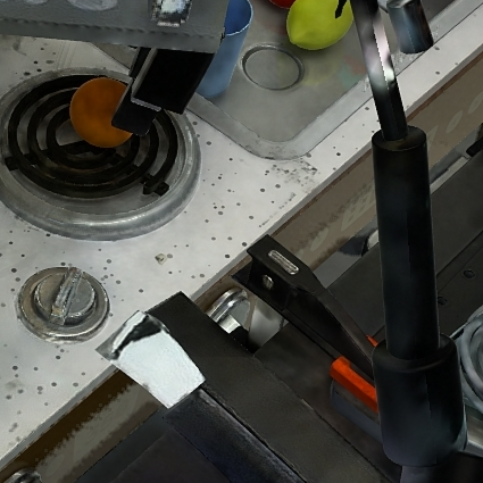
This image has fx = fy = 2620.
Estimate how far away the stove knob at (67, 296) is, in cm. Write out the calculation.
Real size ≈ 3.6 cm
Edges: (38, 312), (91, 285)
Size in pixels = sqrt((91 - 38)^2 + (312 - 285)^2) = 59 px
Depth = focal length * real size / size in pixels = 2620 * 3.6 / 59 = 159.9 cm
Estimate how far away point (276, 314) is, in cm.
133.7
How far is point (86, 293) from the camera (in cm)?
150.7
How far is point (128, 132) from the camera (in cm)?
151.5
